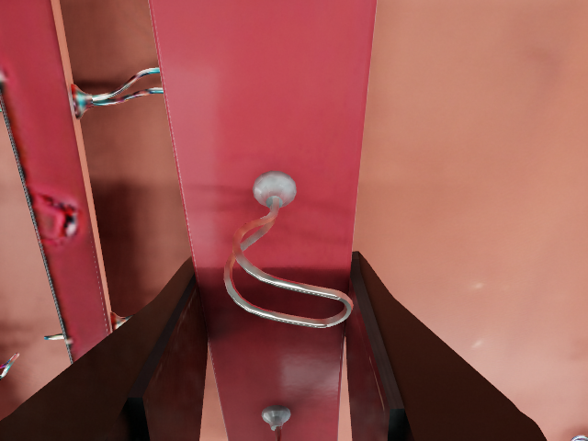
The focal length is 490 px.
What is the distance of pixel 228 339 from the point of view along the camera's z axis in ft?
0.48

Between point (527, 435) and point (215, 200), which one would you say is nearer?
point (527, 435)

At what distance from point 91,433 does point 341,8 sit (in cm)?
8.6

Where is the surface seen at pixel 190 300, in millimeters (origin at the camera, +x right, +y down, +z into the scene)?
(-27, 21, 126)

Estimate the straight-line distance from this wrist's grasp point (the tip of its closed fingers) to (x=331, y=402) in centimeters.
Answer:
4.6

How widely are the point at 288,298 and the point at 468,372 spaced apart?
5.3 centimetres

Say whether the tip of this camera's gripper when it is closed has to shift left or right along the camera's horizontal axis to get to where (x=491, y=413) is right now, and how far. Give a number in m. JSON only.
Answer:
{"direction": "right", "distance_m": 0.040}

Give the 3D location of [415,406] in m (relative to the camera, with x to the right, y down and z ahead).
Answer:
(0.022, 0.034, 0.089)

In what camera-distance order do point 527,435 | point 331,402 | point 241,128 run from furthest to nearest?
1. point 331,402
2. point 241,128
3. point 527,435

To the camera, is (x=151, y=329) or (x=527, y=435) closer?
(x=527, y=435)

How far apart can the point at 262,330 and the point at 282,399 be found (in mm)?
36

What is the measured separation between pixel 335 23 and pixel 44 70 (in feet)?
0.23

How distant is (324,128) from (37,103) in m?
0.07

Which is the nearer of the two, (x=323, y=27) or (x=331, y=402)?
(x=323, y=27)

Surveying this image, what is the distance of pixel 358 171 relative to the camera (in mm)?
110

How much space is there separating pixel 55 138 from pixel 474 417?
0.11 m

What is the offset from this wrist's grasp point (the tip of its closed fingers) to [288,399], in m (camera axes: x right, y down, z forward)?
(0.003, 0.039, 0.011)

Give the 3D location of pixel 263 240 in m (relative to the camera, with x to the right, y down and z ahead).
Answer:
(-0.008, 0.005, 0.122)

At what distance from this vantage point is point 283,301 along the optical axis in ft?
0.45

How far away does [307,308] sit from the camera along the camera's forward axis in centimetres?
13.7

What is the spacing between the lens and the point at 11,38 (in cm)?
10.6

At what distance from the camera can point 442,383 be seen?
9.4 centimetres

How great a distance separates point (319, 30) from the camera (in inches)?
3.57

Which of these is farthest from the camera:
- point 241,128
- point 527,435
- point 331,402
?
point 331,402

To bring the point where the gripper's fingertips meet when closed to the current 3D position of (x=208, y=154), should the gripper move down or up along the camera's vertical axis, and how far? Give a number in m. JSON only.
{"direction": "up", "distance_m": 0.036}

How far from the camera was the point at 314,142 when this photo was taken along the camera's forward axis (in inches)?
4.14

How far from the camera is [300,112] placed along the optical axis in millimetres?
101
